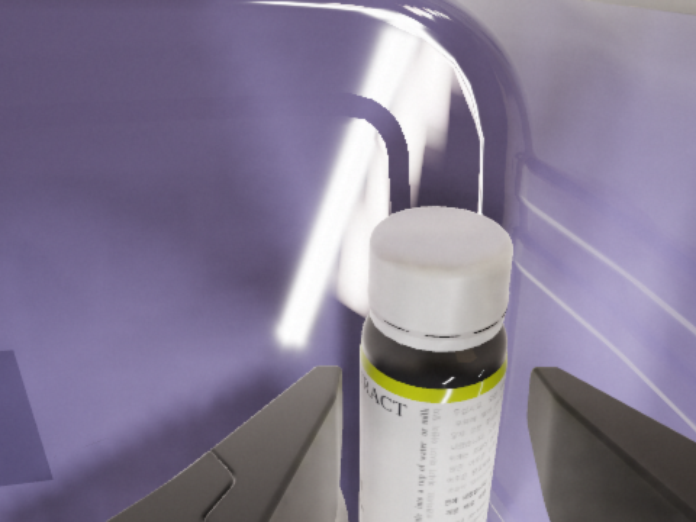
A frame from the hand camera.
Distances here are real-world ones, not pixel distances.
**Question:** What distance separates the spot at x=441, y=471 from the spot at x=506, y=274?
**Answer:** 34 millimeters

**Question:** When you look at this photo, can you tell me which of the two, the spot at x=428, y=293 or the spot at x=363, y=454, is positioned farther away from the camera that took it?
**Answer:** the spot at x=363, y=454

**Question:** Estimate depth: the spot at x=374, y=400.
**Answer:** 105 millimeters

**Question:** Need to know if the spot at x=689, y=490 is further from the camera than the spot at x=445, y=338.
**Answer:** no

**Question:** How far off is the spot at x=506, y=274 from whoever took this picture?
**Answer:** 95 millimeters

